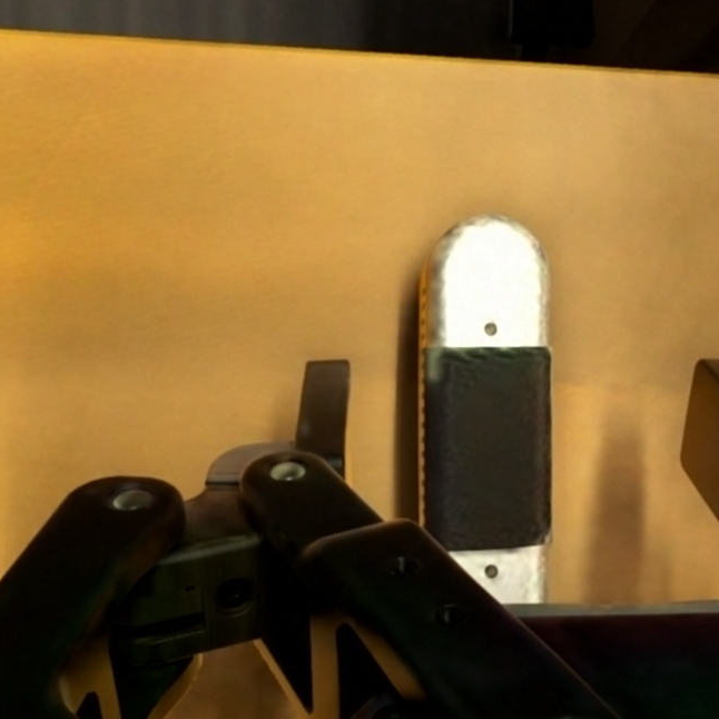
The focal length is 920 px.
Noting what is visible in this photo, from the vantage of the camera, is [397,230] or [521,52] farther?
[521,52]

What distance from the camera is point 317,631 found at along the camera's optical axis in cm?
9.8

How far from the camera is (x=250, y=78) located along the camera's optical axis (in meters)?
0.195

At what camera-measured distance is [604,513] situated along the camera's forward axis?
0.623 feet

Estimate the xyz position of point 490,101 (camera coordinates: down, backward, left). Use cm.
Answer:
(-5.3, -19.4, -2.7)

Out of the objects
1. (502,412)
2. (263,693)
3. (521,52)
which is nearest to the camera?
(502,412)

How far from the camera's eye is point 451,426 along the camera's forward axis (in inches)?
6.55

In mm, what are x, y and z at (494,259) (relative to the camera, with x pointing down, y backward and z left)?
(-18, -169, -25)

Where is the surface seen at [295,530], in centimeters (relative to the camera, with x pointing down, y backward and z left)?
(1.9, -10.2, 0.7)

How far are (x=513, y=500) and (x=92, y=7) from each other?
3.036 ft

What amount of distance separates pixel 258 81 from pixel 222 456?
9.5 centimetres

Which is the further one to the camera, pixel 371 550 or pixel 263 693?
pixel 263 693

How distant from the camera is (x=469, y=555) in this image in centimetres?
16.6

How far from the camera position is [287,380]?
0.628 feet

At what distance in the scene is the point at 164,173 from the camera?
0.194m

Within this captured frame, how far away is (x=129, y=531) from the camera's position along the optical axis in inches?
4.07

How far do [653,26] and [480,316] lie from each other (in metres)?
0.651

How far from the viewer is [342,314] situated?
192 mm

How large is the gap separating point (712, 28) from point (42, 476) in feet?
2.286

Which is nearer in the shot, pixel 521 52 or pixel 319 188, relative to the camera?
pixel 319 188

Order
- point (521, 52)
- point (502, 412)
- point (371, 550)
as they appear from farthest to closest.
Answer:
point (521, 52)
point (502, 412)
point (371, 550)

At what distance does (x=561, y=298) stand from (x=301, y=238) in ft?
0.182

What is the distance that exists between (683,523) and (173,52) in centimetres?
14.4
